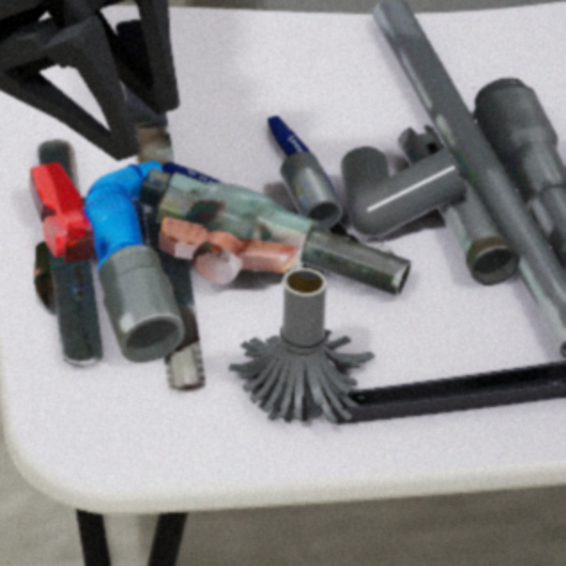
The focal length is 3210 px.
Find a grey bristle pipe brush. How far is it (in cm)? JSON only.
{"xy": [300, 345], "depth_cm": 160.7}
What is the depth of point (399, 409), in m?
1.62
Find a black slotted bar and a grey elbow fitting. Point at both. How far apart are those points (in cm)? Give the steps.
Black slotted bar: pixel (425, 391), depth: about 163.4 cm
Grey elbow fitting: pixel (406, 190), depth: about 171.0 cm
Difference in the image plane: about 10.3 cm
Depth difference = 171.0 - 163.4 = 7.6 cm
Distance = sqrt(difference in the image plane^2 + depth difference^2) = sqrt(10.3^2 + 7.6^2) = 12.8 cm
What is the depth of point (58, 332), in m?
1.67
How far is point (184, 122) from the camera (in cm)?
180.5
